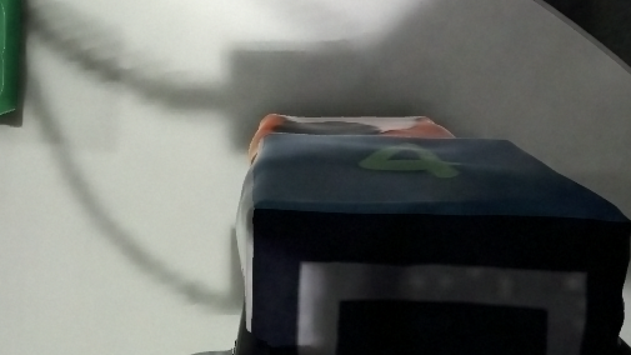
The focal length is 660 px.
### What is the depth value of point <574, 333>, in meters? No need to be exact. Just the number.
0.13

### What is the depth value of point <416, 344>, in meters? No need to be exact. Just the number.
0.13

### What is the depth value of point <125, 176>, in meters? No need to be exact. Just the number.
0.29

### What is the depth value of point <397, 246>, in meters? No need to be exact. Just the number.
0.13

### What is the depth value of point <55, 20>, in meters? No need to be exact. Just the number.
0.28

